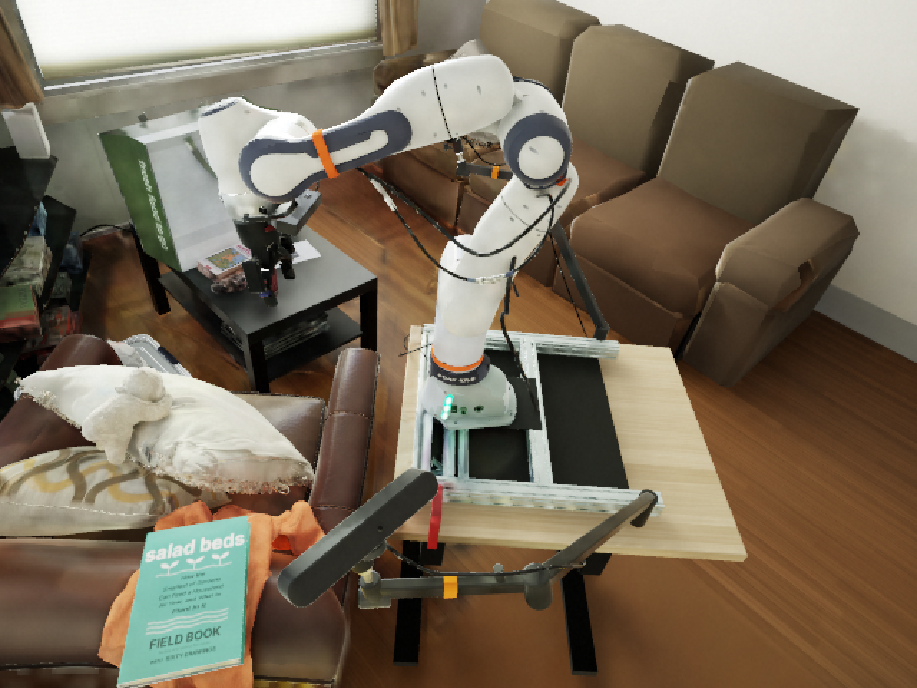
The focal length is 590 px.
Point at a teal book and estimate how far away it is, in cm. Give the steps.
Pixel: (181, 628)
Edges: (180, 677), (187, 526)
Size in pixels = √((187 - 180)² + (677 - 526)²) = 151 px
True size ≈ 23.4 cm
Distance from the camera = focal length × true size / size in pixels = 590 × 23.4 / 151 = 91.4 cm
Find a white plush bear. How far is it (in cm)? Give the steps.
Pixel: (108, 436)
Edges: (96, 447), (162, 378)
Size in pixels = √((162 - 96)² + (447 - 378)²) = 95 px
True size ≈ 17.5 cm
Distance from the camera = focal length × true size / size in pixels = 590 × 17.5 / 95 = 108.7 cm
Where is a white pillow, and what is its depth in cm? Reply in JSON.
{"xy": [204, 440], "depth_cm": 114.4}
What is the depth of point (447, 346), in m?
1.218
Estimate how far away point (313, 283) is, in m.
2.187
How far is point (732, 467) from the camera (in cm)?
233.4
